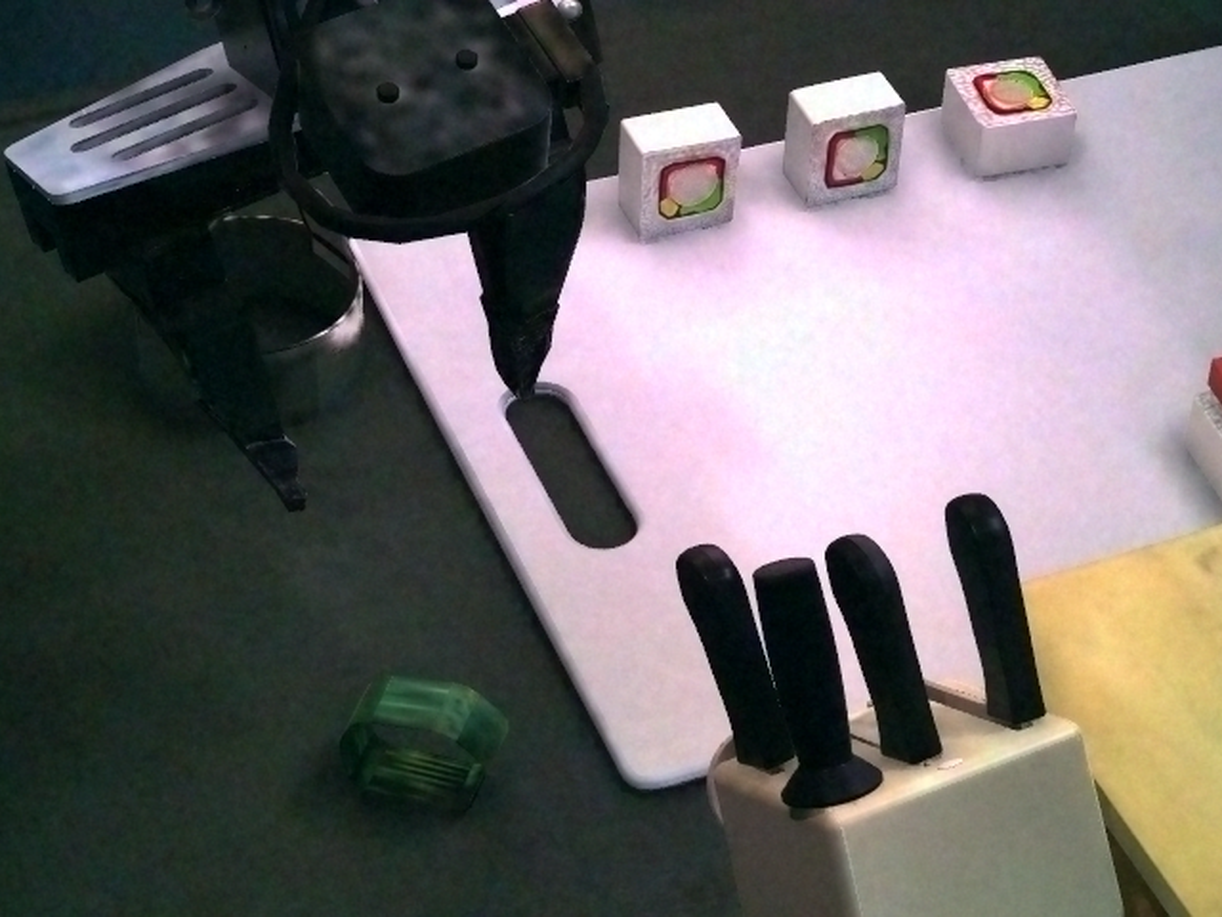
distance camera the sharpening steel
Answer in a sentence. The distance from the camera to the sharpening steel is 71.7 cm.
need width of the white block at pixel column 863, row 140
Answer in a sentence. Side to side, the width of the white block at pixel column 863, row 140 is about 4.3 cm.
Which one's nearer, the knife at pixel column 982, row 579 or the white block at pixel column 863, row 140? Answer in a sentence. Of the knife at pixel column 982, row 579 and the white block at pixel column 863, row 140, the shallower in depth is the knife.
